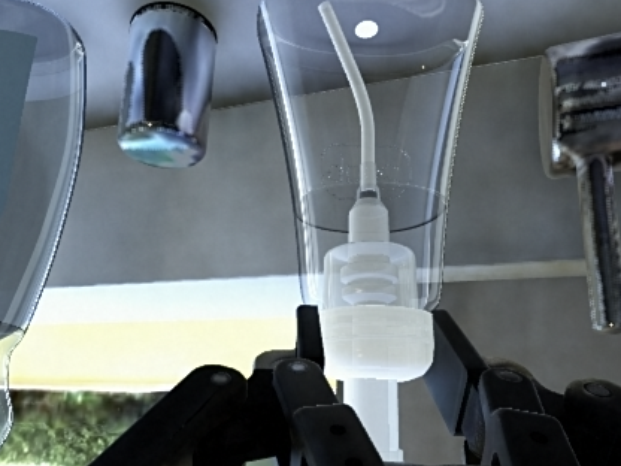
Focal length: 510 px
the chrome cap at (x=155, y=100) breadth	1.5 inches
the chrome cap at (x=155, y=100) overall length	2.8 inches
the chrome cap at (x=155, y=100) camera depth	8.3 inches
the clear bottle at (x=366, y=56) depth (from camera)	6.3 inches
